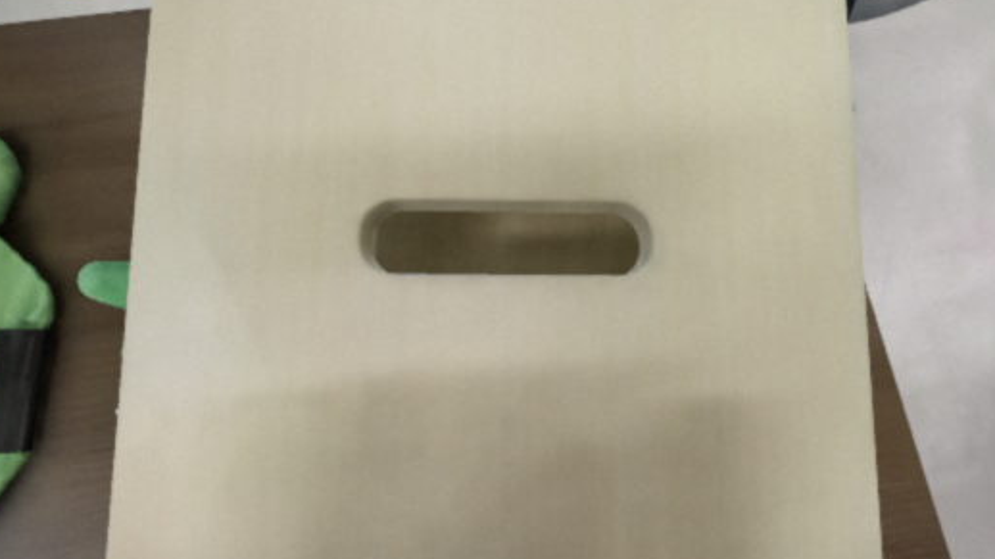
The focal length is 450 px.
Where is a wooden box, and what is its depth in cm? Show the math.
Location: (371, 381)
Opposite edges: (128, 282), (865, 312)
Size in pixels = √((865 - 128)² + (312 - 282)²) = 738 px
Real size ≈ 14.7 cm
Distance from the camera = focal length · real size / size in pixels = 450 · 14.7 / 738 = 9.0 cm
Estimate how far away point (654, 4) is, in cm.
9.7
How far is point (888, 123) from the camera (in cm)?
104.6
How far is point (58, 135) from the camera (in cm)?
21.4
